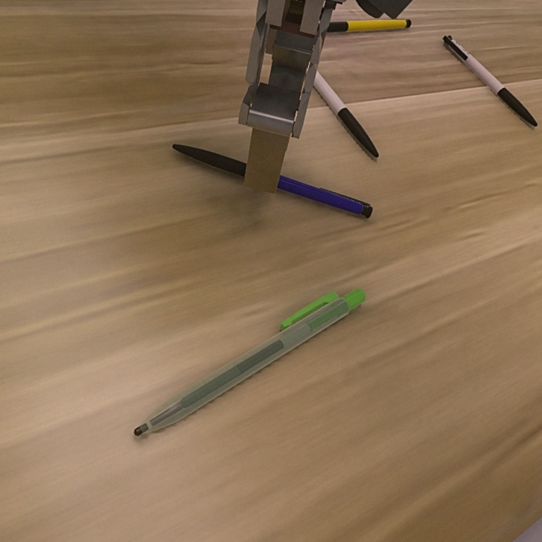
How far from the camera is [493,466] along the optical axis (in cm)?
26.2

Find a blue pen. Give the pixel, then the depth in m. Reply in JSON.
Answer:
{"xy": [301, 187], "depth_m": 0.319}

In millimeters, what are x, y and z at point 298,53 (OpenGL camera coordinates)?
(16, 124, -264)

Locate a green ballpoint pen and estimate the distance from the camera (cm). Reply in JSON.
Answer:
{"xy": [287, 340], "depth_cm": 25.4}

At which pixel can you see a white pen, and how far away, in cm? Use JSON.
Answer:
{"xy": [364, 138], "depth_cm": 36.8}

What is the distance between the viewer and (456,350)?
295 millimetres

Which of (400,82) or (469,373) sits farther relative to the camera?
(400,82)

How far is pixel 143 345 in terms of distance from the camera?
0.795 feet

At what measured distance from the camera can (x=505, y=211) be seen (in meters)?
0.380

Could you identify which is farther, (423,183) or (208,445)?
(423,183)

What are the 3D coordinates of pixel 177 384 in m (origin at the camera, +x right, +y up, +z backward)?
(-0.046, -0.055, -0.237)

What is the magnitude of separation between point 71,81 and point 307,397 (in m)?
0.266

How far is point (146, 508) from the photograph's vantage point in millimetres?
207

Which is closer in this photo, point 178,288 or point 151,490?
point 151,490

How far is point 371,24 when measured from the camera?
0.474m

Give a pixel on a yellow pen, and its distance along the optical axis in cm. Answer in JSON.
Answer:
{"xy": [369, 25], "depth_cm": 47.3}

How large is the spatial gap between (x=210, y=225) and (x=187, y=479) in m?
0.141

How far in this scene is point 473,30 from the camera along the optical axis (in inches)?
21.69

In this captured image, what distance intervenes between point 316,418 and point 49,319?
0.141 meters

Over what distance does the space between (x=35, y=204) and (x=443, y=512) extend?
267 millimetres

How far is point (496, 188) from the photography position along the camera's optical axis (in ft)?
1.290
